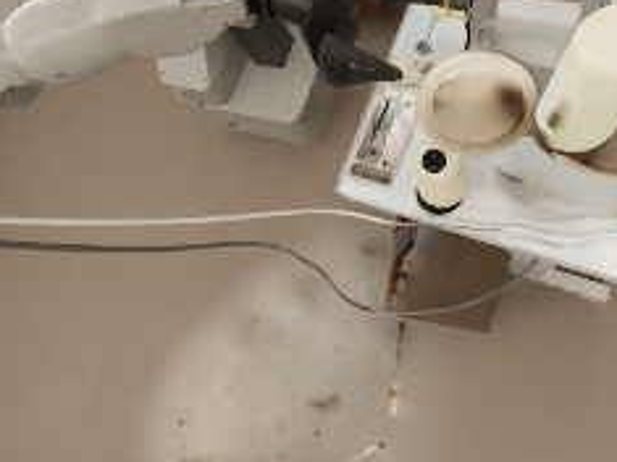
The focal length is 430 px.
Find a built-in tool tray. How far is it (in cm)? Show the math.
Position in the image: (397, 122)
Edge pixels: (360, 125), (409, 143)
Span in the image = sqrt((409 - 360)**2 + (143 - 125)**2) = 52 px
Actual span ~ 9.0 cm
Depth = focal length * actual span / span in the image = 430 * 9.0 / 52 = 74.4 cm
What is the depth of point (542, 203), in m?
0.61
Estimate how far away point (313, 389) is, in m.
1.35
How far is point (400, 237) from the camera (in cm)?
109.2
